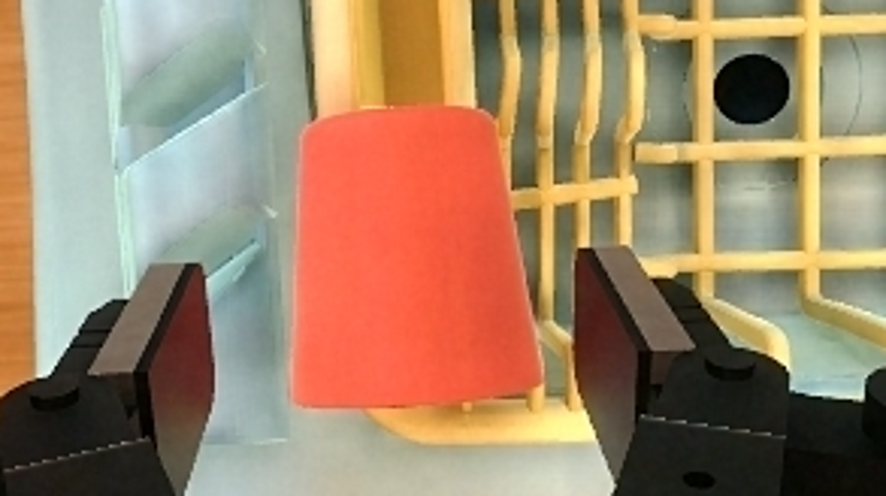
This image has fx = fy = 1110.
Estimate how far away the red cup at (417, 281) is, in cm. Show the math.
Real size ≈ 4.6 cm
Edges: (417, 106), (417, 404)
Size in the image = 404 - 106 = 298 px
Distance = focal length · real size / size in the image = 1110 · 4.6 / 298 = 17.1 cm
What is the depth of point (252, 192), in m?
0.202
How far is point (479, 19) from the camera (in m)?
0.263
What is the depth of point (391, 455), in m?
0.220
